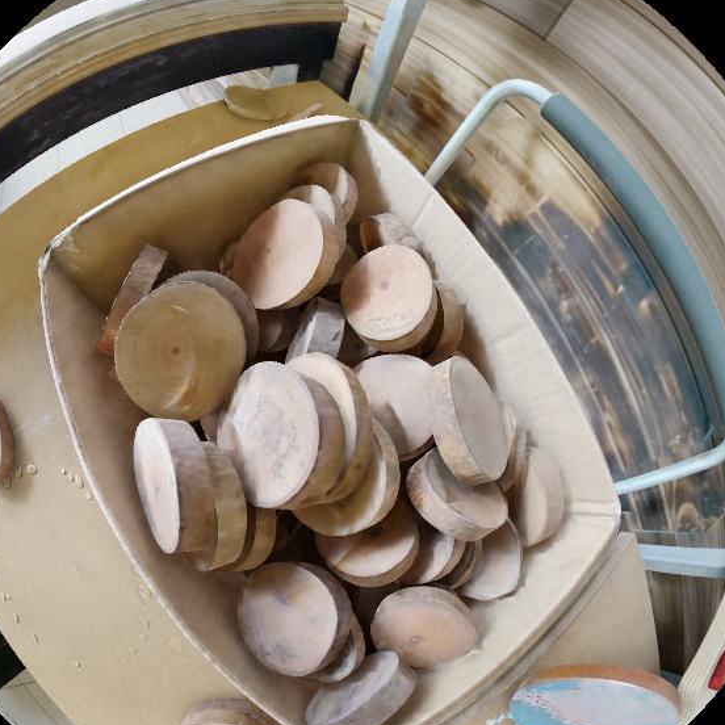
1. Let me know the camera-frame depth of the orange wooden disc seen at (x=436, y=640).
150 millimeters
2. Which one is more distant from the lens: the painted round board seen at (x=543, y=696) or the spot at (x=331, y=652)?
The painted round board seen at (x=543, y=696)
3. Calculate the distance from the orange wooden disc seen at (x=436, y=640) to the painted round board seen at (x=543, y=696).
164 millimeters
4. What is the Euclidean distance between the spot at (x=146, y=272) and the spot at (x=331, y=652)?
248 millimeters
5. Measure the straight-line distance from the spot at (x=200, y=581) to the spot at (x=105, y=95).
456 millimeters
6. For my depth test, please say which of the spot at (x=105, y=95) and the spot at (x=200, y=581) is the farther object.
The spot at (x=105, y=95)
